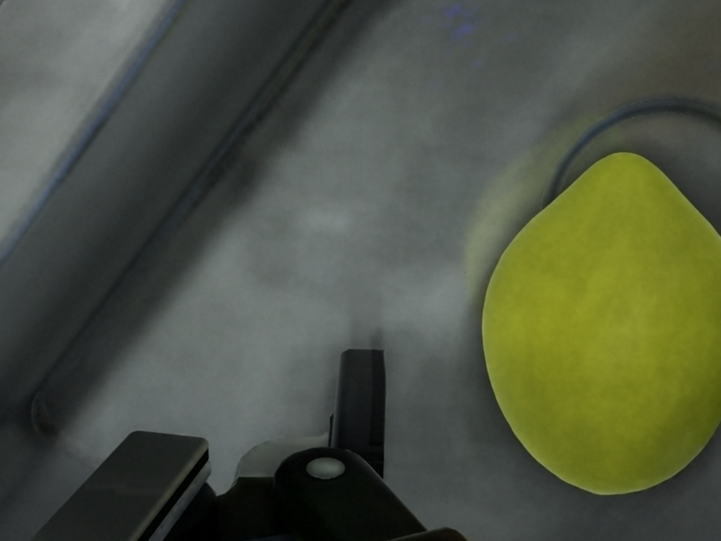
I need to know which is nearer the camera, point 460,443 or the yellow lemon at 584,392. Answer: The yellow lemon at 584,392, I think.
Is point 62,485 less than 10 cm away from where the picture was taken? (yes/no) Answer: no
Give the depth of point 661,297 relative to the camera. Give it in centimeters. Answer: It's 14.4 cm away.
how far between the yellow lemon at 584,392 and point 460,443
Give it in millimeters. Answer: About 50 mm, straight-line.
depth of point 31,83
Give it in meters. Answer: Somewhere near 0.102 m.
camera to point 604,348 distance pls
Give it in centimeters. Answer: It's about 14.5 cm away.
